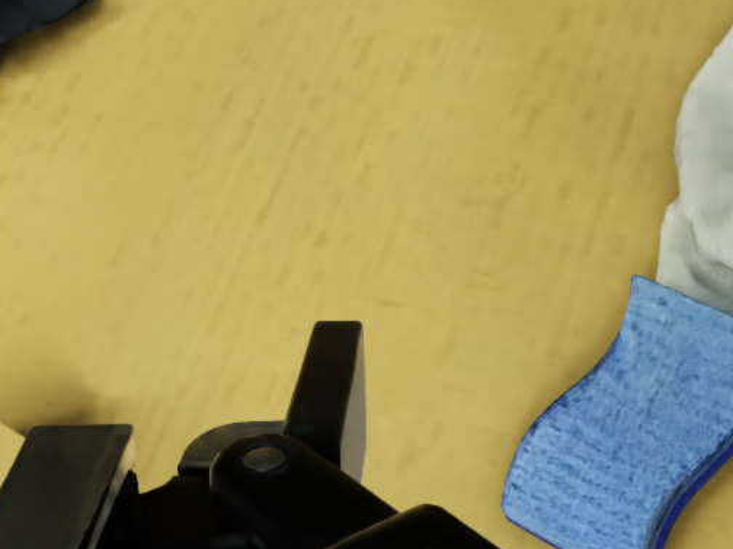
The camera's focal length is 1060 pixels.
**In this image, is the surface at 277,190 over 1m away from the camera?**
Nope

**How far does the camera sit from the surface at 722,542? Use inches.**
16in

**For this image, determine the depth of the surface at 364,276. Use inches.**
19in

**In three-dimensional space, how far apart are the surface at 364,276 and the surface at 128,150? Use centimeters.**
14cm

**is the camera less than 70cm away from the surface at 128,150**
Yep

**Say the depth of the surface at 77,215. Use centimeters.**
50cm

